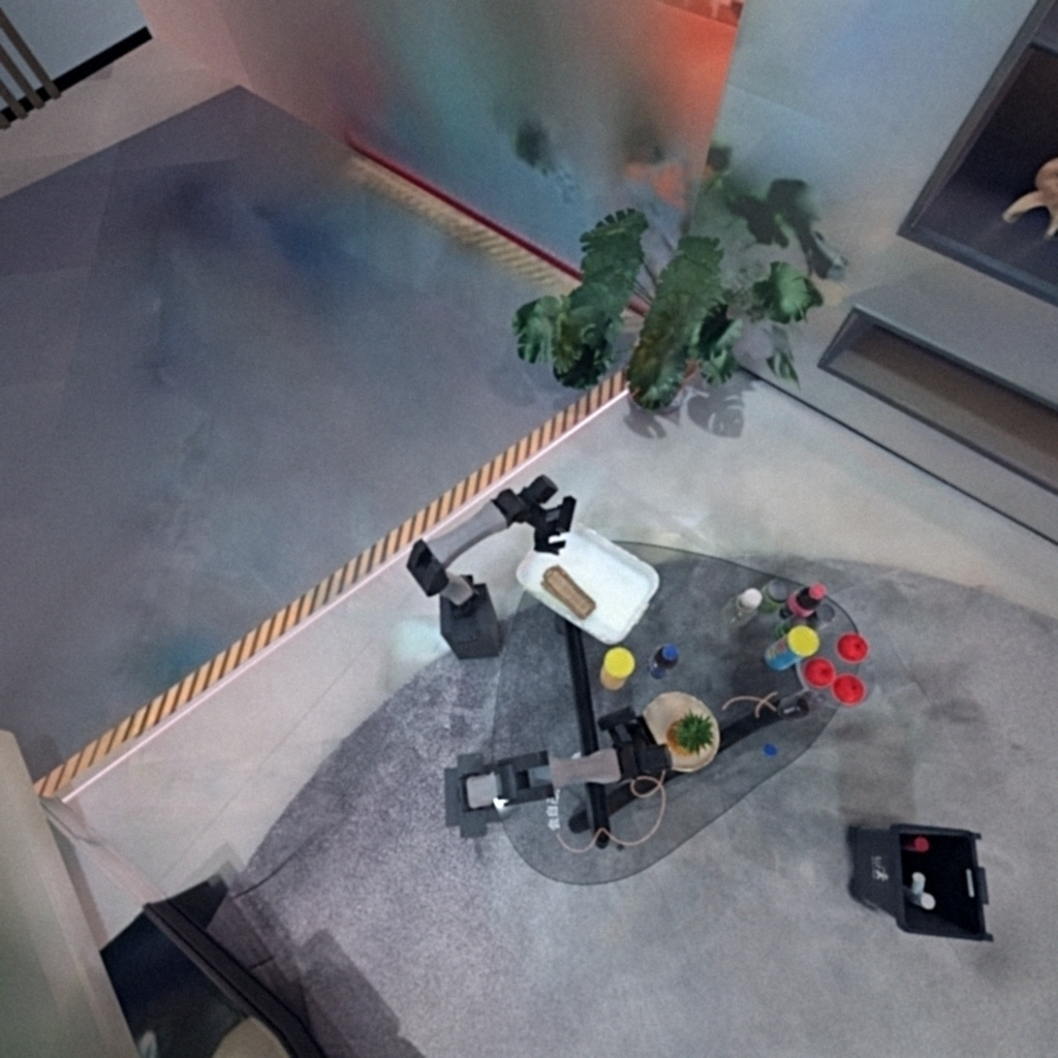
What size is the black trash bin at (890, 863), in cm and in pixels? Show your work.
Actual span ≈ 34.5 cm
Opposite edges: (853, 873), (987, 886)
Span in pixels = sqrt((987 - 853)^2 + (886 - 873)^2) = 135 px
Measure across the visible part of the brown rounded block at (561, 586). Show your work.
Actual span ≈ 17.8 cm
Opposite edges: (545, 570), (589, 615)
Span in pixels = sqrt((589 - 545)^2 + (615 - 570)^2) = 63 px
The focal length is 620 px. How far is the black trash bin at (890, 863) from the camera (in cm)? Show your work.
Distance = focal length * actual span / span in pixels = 620 * 34.5 / 135 = 158.4 cm
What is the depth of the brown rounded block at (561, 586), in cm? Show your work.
Distance = focal length * actual span / span in pixels = 620 * 17.8 / 63 = 175.2 cm
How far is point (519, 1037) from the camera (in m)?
1.687
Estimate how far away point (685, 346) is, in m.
1.924
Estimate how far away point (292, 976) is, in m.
1.759
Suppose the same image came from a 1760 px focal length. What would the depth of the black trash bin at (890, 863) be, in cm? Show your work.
Distance = focal length * actual span / span in pixels = 1760 * 34.5 / 135 = 449.8 cm
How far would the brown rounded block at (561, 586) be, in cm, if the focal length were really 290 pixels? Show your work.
Distance = focal length * actual span / span in pixels = 290 * 17.8 / 63 = 81.9 cm
